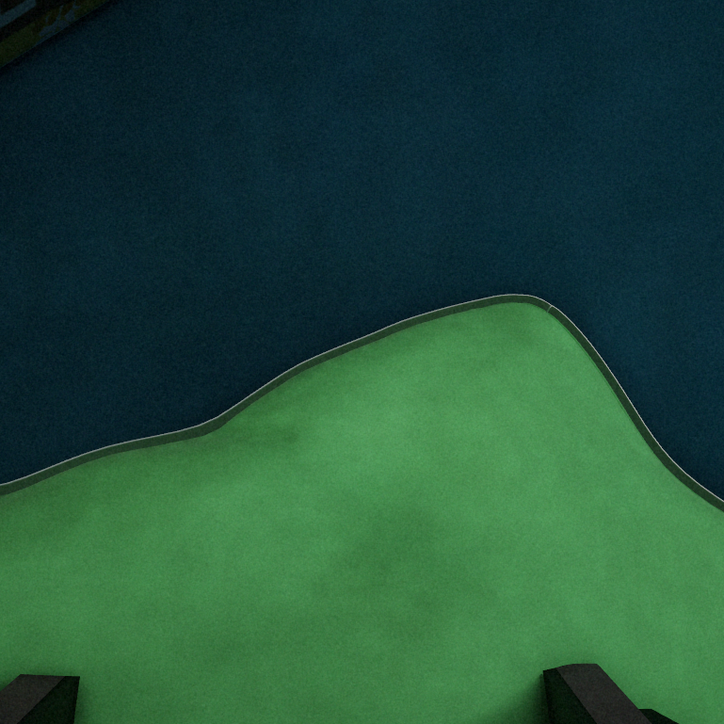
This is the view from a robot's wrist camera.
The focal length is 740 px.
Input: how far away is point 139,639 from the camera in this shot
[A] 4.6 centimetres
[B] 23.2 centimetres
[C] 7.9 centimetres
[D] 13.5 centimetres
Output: C
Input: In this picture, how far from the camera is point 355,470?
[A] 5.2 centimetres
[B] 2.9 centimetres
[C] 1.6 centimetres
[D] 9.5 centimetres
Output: D
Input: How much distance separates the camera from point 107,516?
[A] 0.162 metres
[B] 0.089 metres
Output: B
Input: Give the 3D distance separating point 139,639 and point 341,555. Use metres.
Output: 0.024 metres
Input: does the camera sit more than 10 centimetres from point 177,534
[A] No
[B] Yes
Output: A
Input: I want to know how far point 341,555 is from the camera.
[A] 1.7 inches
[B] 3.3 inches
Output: B
